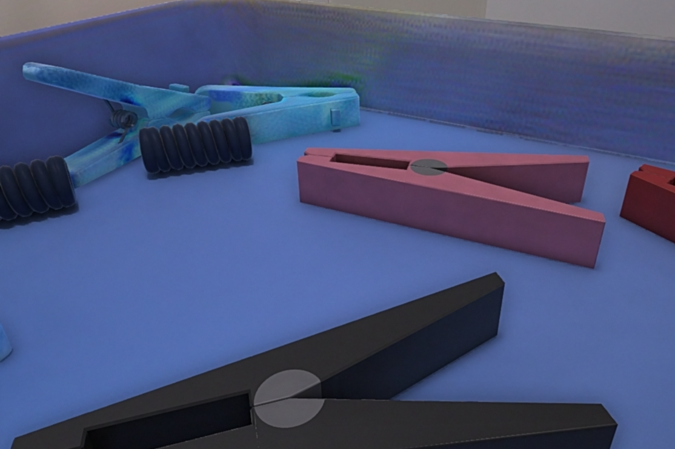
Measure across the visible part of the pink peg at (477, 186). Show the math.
Actual size ≈ 7.1 cm
Edges: (307, 148), (604, 215)
Size in the image = √((604 − 307)² + (215 − 148)²) = 304 px
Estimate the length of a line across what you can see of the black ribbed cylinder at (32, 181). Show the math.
Actual size ≈ 1.1 cm
Edges: (30, 164), (38, 212)
Size in the image = √((38 − 30)² + (212 − 164)²) = 49 px
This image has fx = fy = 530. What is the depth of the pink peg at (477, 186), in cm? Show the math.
Distance = focal length × actual size ÷ size in the image = 530 × 7.1 ÷ 304 = 12.4 cm
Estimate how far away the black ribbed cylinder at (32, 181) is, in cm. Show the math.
Distance = focal length × actual size ÷ size in the image = 530 × 1.1 ÷ 49 = 11.9 cm
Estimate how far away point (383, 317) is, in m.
0.081
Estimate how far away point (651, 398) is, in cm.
8.3
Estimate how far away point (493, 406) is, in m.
0.067
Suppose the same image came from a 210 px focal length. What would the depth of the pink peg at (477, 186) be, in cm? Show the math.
Distance = focal length × actual size ÷ size in the image = 210 × 7.1 ÷ 304 = 4.9 cm
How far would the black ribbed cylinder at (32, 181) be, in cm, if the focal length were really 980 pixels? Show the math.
Distance = focal length × actual size ÷ size in the image = 980 × 1.1 ÷ 49 = 22.0 cm
